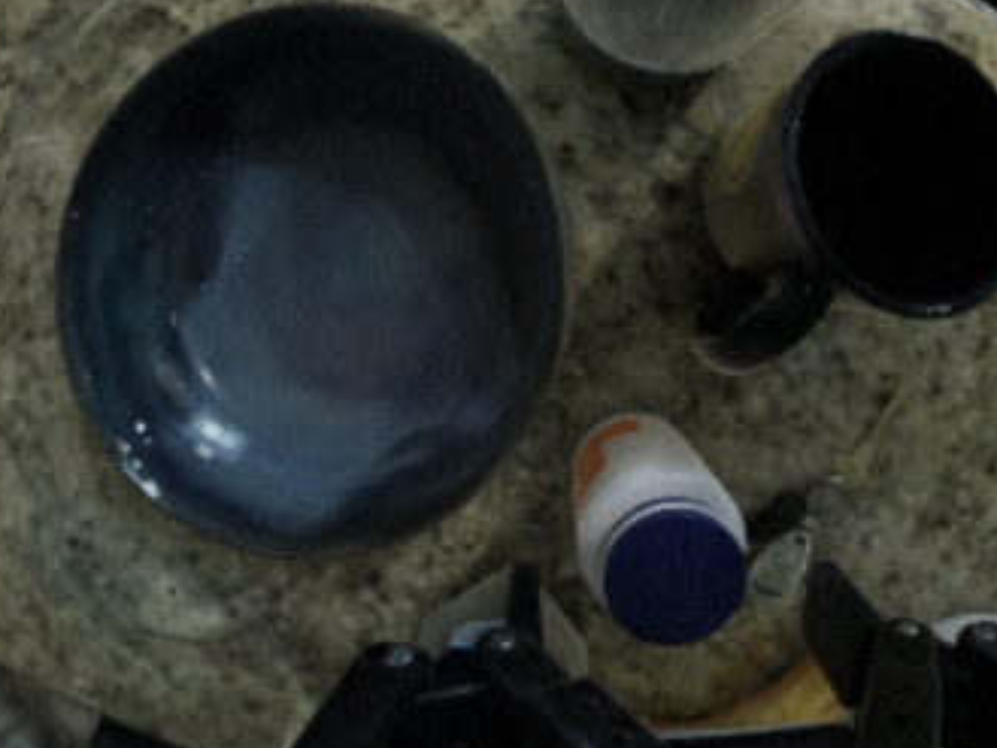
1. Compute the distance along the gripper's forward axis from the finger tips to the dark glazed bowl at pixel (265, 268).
Around 9.7 cm forward.
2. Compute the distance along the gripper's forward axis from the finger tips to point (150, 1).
Around 10.8 cm forward.
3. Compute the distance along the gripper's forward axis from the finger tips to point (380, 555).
Around 10.7 cm forward.
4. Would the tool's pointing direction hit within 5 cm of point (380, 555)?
no
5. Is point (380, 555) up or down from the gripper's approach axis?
To aim directly at point (380, 555), the end effector must shift, in its own frame, down.
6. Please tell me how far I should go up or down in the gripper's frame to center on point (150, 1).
The gripper's vertical error to point (150, 1), expressed in its own frame, is 22.2 cm up.
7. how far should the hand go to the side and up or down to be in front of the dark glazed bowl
I'd say 14.5 cm to the left and 8.6 cm up.
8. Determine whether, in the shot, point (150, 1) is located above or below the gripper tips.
Point (150, 1) appears above the gripper tips in the shot.
